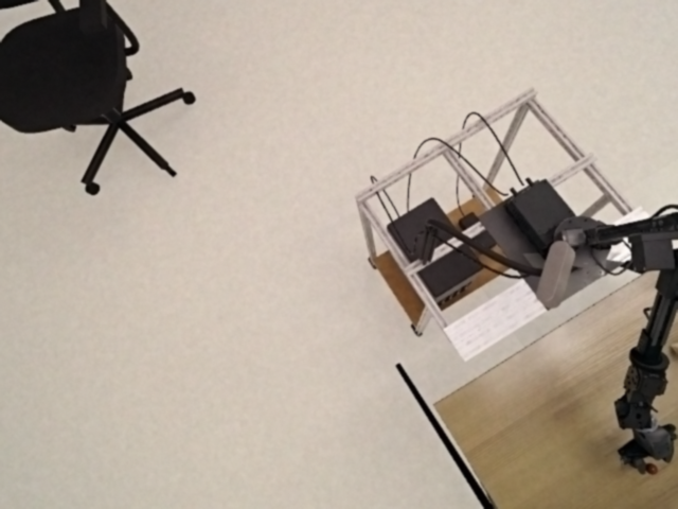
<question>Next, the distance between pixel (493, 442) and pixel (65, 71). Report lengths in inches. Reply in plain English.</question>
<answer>Roughly 69.6 inches.</answer>
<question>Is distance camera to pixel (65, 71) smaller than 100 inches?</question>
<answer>Yes.</answer>
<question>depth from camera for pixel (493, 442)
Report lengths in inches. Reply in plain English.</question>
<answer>Around 33.4 inches.</answer>
